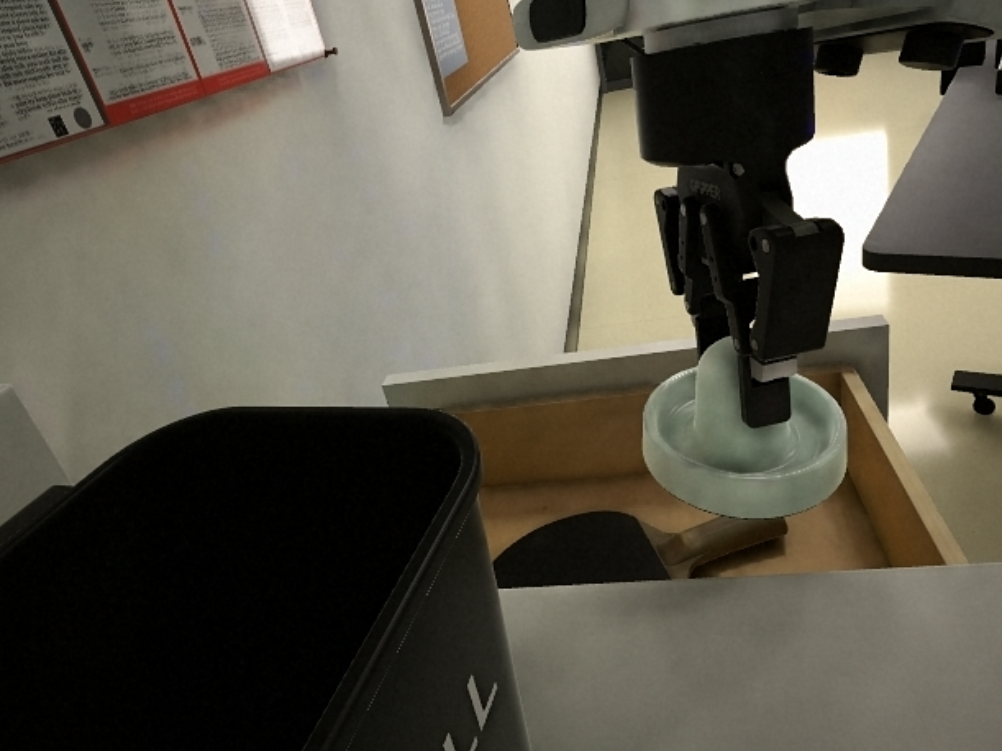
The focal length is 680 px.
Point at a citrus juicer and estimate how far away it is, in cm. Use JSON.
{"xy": [683, 422], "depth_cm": 37.0}
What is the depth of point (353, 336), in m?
0.69
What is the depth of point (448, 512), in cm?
15.4
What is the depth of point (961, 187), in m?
0.71
